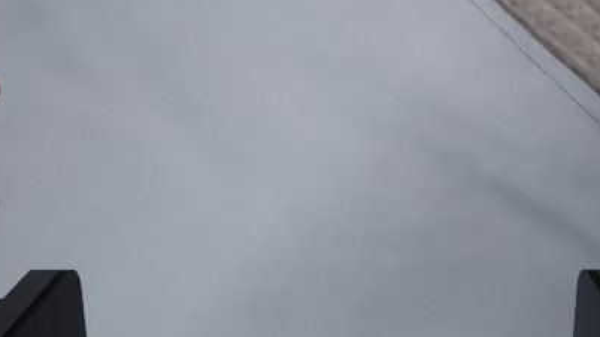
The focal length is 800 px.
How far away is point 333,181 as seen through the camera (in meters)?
0.30

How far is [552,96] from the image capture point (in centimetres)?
27.0

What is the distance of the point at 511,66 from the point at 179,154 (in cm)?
13.3

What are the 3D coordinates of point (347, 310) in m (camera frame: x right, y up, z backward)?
(0.017, -0.052, -0.292)

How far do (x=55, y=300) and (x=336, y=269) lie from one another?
0.569 ft

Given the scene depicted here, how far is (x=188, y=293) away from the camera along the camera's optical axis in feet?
1.03

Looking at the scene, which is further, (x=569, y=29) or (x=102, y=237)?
(x=102, y=237)

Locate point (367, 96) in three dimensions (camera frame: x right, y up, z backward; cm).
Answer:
(2.5, 2.7, -29.3)

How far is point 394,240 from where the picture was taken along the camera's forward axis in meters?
0.29

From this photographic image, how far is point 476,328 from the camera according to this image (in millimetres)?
275

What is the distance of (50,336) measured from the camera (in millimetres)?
127

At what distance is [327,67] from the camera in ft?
0.98

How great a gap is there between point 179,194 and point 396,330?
100 millimetres

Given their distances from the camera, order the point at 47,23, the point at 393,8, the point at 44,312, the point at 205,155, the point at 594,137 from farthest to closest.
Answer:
the point at 47,23
the point at 205,155
the point at 393,8
the point at 594,137
the point at 44,312

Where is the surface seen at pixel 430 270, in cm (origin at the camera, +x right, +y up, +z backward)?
(4.6, -3.6, -28.2)

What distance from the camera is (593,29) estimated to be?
0.27 metres

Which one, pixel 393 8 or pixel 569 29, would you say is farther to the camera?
pixel 393 8

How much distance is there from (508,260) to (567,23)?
8.6 cm

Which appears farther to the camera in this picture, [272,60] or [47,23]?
[47,23]

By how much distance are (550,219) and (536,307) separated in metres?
0.03

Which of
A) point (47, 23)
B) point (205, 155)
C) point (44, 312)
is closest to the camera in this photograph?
point (44, 312)

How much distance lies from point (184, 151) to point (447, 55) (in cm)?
11.0

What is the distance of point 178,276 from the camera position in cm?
31.7
